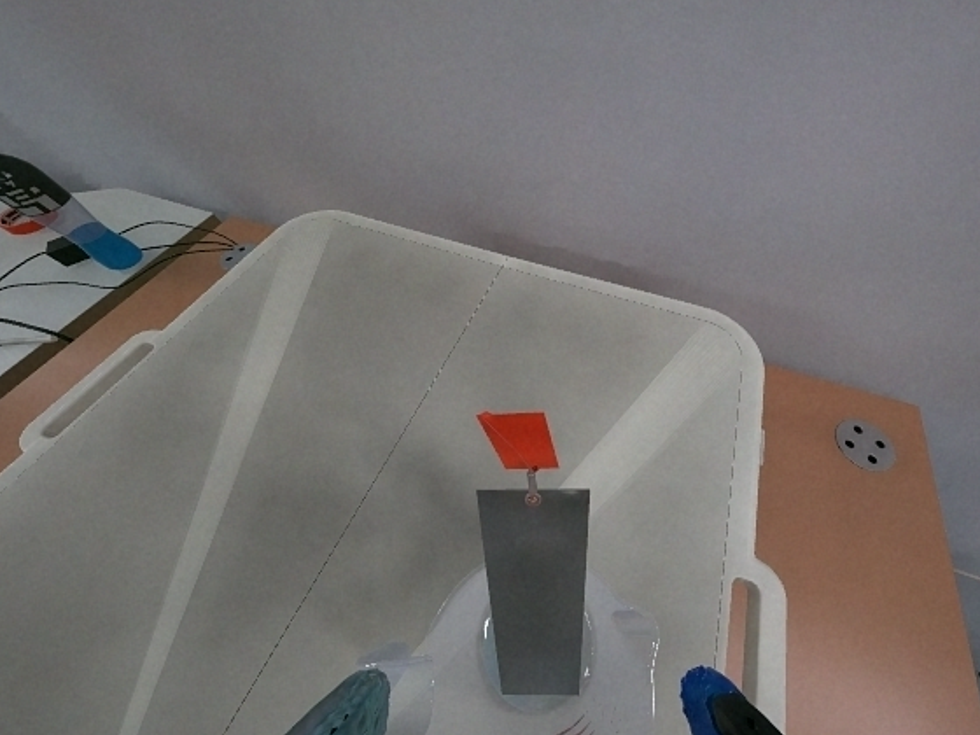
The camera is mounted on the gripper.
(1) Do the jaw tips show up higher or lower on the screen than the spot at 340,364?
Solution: Lower
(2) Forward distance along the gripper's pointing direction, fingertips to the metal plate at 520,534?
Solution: 4.8cm
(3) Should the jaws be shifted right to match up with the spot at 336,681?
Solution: No
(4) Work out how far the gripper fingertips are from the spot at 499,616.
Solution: 8.4cm
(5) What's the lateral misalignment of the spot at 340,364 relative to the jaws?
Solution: Left: 17.8cm
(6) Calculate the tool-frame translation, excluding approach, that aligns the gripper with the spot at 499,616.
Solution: Left: 1.8cm / down: 6.0cm
